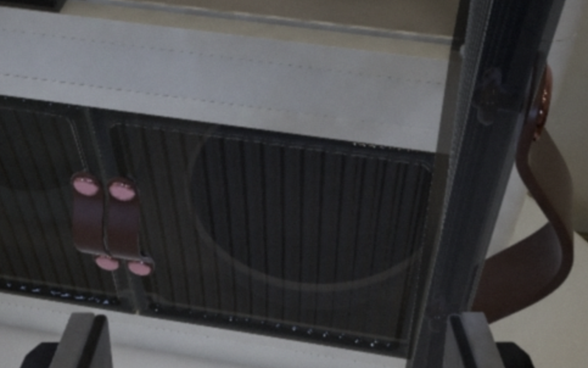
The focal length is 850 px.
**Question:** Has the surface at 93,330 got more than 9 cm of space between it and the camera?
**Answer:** Yes.

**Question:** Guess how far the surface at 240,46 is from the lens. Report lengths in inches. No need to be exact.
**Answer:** 16

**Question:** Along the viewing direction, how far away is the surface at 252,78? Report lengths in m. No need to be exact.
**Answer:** 0.41

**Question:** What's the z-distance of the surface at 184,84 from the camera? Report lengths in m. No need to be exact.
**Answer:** 0.43

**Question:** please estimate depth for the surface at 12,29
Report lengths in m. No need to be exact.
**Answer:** 0.42

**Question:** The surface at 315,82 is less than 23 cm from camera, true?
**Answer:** No.

